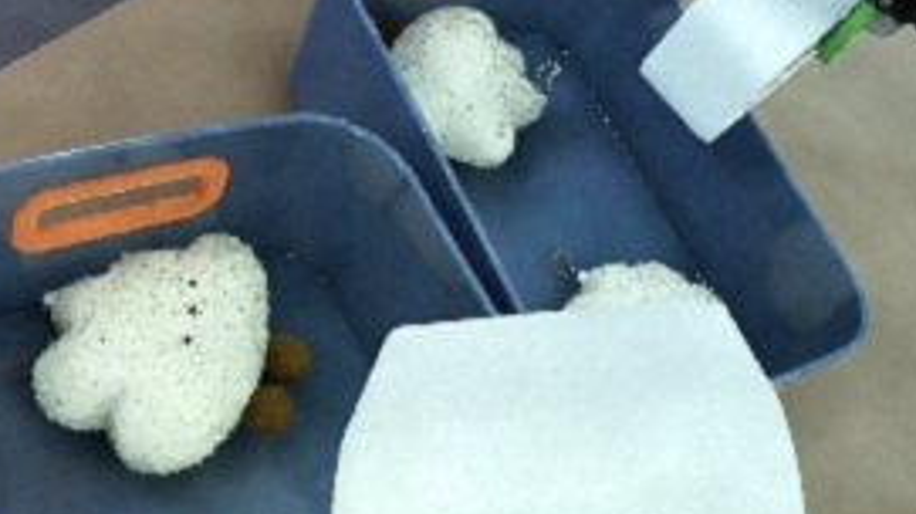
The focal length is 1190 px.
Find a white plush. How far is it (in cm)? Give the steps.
Position in the image: (147, 383)
Opposite edges: (51, 419), (270, 309)
Apparent size = sqrt((270 - 51)**2 + (419 - 309)**2) = 245 px
Real size ~ 9.0 cm
Distance = focal length * real size / apparent size = 1190 * 9.0 / 245 = 43.7 cm
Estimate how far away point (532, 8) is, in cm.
68.8
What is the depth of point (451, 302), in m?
0.479
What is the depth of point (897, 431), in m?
0.693
